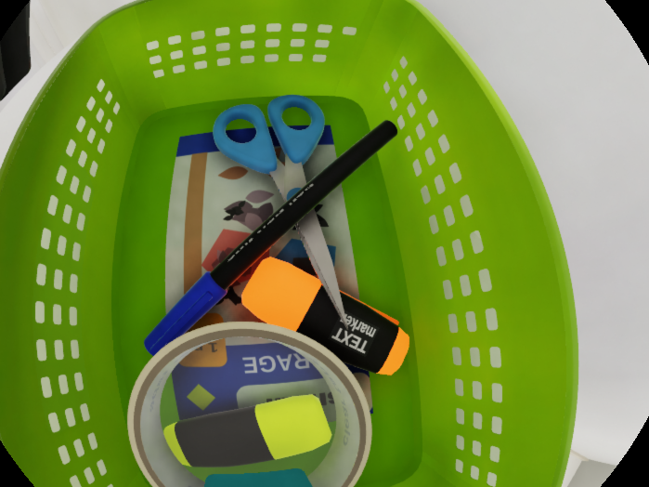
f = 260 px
- The tape roll located at (x=212, y=411) is how far from the camera?
A) 46 millimeters
B) 64 millimeters
- B) 64 millimeters
- Check whether the distance from the camera to the blue handled scissors located at (x=266, y=161) is below 90 millimeters.
A) Yes
B) No
- B) No
- Which is closer to the camera if you compare the point at (x=514, y=216) and the point at (x=363, y=476)?
A) the point at (x=514, y=216)
B) the point at (x=363, y=476)
- A) the point at (x=514, y=216)
- What's the distance from my viewpoint to the point at (x=475, y=170)?
A) 137 millimeters
B) 75 millimeters
- B) 75 millimeters
- checking depth order, the point at (x=390, y=421) or the point at (x=379, y=186) nearer the camera?
A) the point at (x=379, y=186)
B) the point at (x=390, y=421)
- B) the point at (x=390, y=421)
